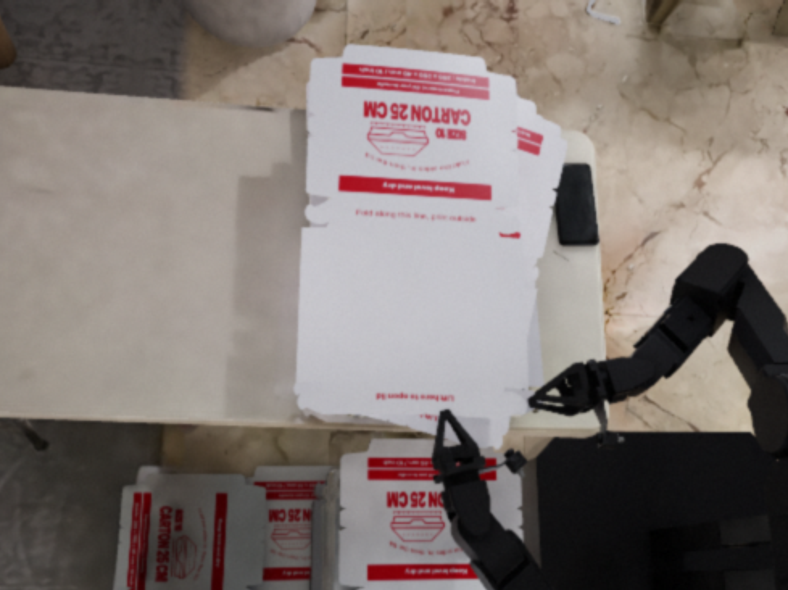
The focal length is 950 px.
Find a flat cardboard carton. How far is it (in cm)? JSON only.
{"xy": [405, 332], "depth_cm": 150.0}
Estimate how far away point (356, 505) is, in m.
1.832
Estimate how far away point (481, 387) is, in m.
1.494
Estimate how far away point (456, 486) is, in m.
1.402
